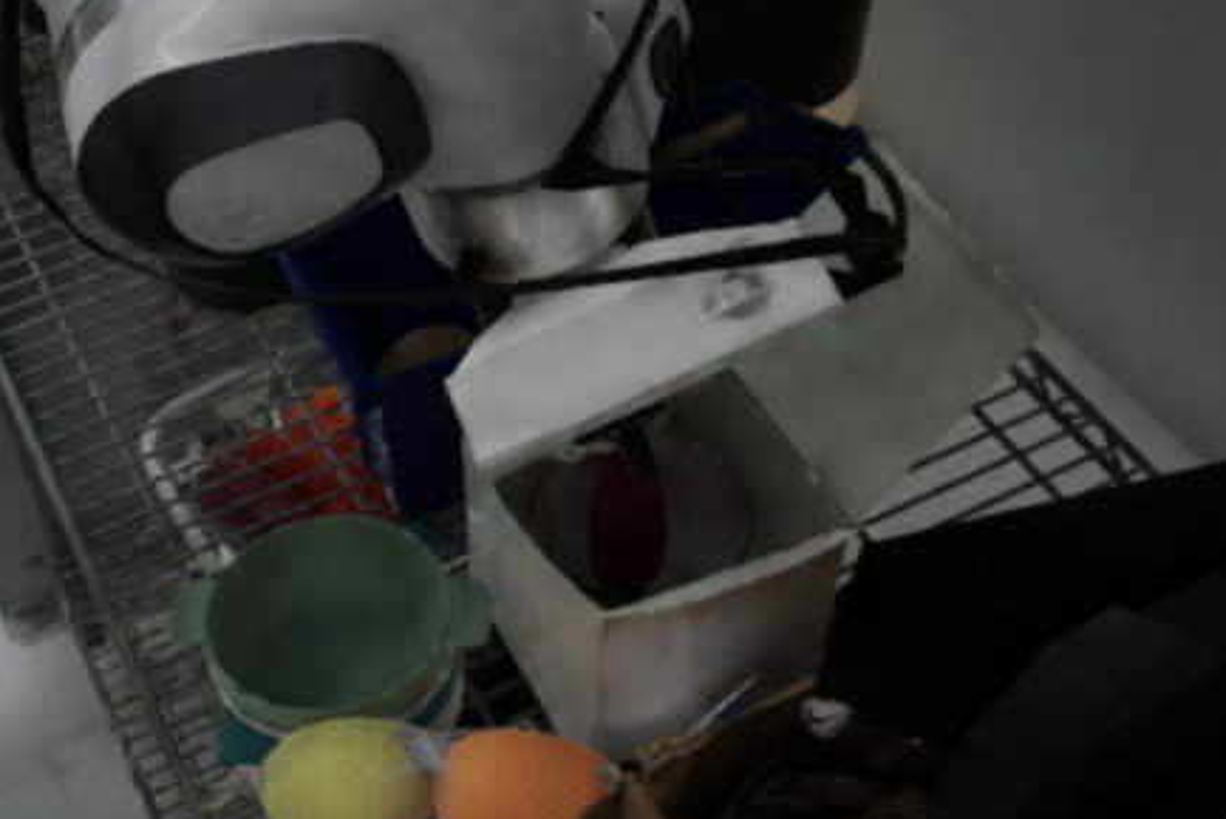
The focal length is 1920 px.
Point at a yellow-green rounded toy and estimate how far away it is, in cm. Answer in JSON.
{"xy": [321, 789], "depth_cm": 82.6}
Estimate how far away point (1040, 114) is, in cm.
198.1
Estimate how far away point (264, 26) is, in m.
0.576
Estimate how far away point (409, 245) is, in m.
1.050
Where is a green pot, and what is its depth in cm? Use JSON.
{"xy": [293, 607], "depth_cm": 97.5}
